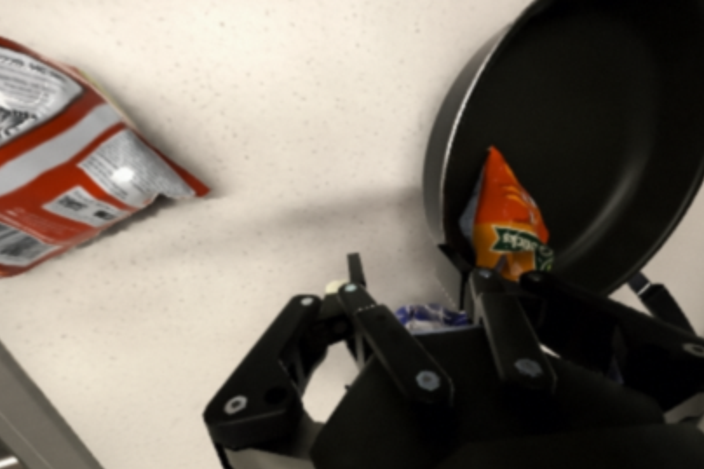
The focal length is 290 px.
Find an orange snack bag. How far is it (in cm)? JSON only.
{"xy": [504, 232], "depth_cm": 22.7}
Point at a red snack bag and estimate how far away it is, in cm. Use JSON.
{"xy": [4, 124], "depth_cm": 13.9}
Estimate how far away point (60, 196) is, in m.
0.157
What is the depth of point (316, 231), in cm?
25.5
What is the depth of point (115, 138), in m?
0.160
